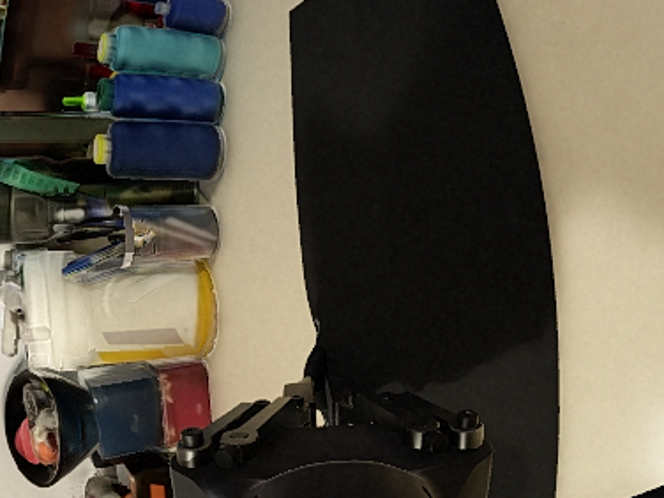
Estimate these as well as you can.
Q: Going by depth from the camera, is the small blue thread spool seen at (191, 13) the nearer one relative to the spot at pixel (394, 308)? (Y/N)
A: N
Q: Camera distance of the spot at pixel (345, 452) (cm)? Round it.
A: 12 cm
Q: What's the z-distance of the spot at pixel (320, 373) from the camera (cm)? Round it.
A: 23 cm
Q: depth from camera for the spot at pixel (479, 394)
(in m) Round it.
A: 0.19 m
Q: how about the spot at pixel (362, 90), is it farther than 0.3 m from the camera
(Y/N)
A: N
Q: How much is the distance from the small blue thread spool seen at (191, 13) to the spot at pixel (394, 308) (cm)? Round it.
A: 32 cm
